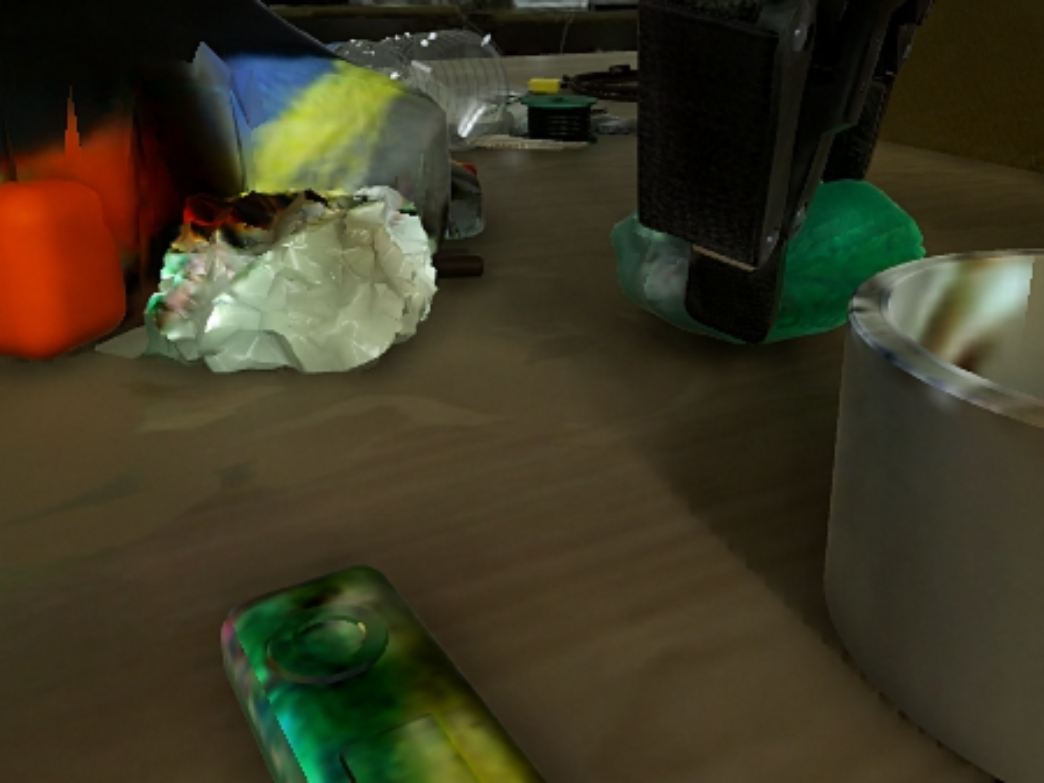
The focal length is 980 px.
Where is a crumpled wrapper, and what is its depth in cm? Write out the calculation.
Position in the image: (377, 270)
Opposite edges: (158, 287), (434, 276)
Span in pixels = sqrt((434 - 158)^2 + (287 - 276)^2) = 276 px
Real span ≈ 7.7 cm
Depth = focal length * real span / span in pixels = 980 * 7.7 / 276 = 27.3 cm
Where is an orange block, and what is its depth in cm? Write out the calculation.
Position in the image: (59, 282)
Opposite edges: (30, 181), (30, 359)
Span in pixels = 359 - 181 = 178 px
Real span ≈ 4.7 cm
Depth = focal length * real span / span in pixels = 980 * 4.7 / 178 = 25.9 cm
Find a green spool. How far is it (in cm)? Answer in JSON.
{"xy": [573, 117], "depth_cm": 59.2}
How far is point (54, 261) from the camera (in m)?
0.255
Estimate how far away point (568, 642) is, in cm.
15.1
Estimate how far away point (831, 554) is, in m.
0.155
